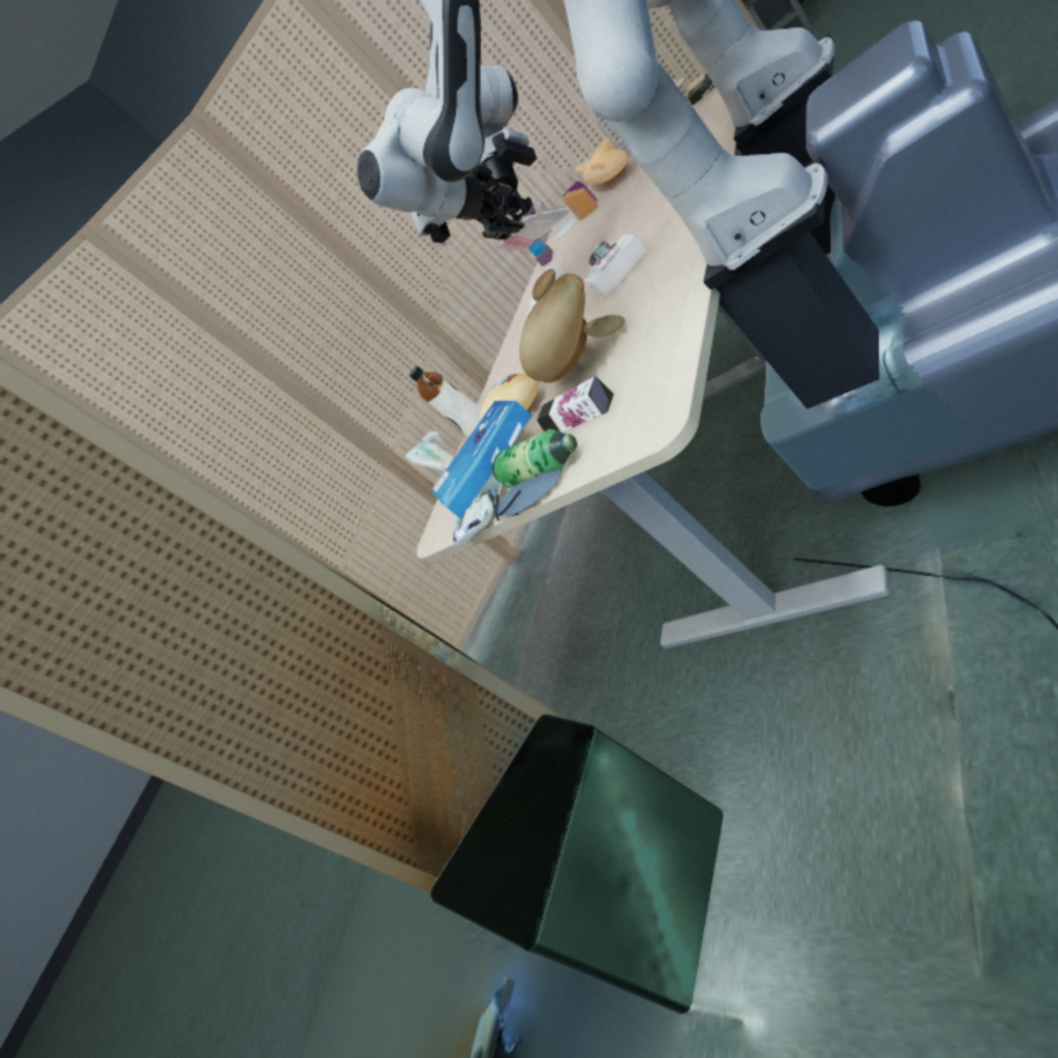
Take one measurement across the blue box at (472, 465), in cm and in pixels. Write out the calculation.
Actual size ≈ 23.6 cm
Edge pixels: (445, 506), (517, 402)
Size in the image = √((517 - 445)² + (506 - 402)²) = 126 px
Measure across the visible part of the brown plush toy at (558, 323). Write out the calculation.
Actual size ≈ 16.2 cm
Edge pixels: (520, 361), (585, 297)
Size in the image = √((585 - 520)² + (361 - 297)²) = 91 px
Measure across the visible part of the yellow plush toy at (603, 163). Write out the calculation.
Actual size ≈ 13.5 cm
Edge pixels: (586, 181), (619, 148)
Size in the image = √((619 - 586)² + (181 - 148)²) = 47 px
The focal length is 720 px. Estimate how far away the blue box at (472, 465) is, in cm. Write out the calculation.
Distance from the camera = focal length × actual size / size in the image = 720 × 23.6 / 126 = 134.9 cm
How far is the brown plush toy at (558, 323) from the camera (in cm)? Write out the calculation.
Distance from the camera = focal length × actual size / size in the image = 720 × 16.2 / 91 = 128.2 cm
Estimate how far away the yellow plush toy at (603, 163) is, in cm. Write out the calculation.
Distance from the camera = focal length × actual size / size in the image = 720 × 13.5 / 47 = 206.8 cm
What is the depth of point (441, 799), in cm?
151.2
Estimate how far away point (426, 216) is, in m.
1.264
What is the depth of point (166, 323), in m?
2.107
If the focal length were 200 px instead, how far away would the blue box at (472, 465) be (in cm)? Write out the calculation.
Distance from the camera = focal length × actual size / size in the image = 200 × 23.6 / 126 = 37.5 cm
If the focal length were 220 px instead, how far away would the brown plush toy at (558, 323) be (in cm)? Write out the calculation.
Distance from the camera = focal length × actual size / size in the image = 220 × 16.2 / 91 = 39.2 cm
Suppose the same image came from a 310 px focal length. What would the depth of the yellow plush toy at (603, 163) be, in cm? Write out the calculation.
Distance from the camera = focal length × actual size / size in the image = 310 × 13.5 / 47 = 89.0 cm
